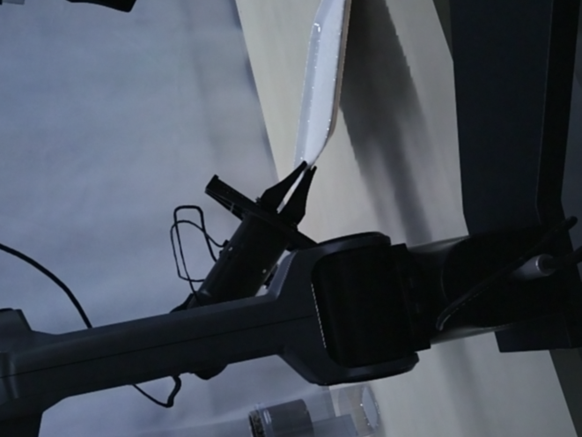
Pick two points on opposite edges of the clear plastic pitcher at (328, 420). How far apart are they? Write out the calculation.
True span ≈ 16.7 cm
Edges: (265, 434), (378, 409)
Span in the image = √((378 - 265)² + (434 - 409)²) = 116 px
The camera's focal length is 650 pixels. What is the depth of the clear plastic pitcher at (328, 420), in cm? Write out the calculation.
Depth = focal length · true span / span in the image = 650 · 16.7 / 116 = 93.6 cm
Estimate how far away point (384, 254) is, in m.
0.446
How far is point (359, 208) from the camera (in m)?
0.872
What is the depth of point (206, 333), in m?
0.426
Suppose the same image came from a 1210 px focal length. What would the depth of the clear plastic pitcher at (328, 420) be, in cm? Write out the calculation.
Depth = focal length · true span / span in the image = 1210 · 16.7 / 116 = 174.2 cm
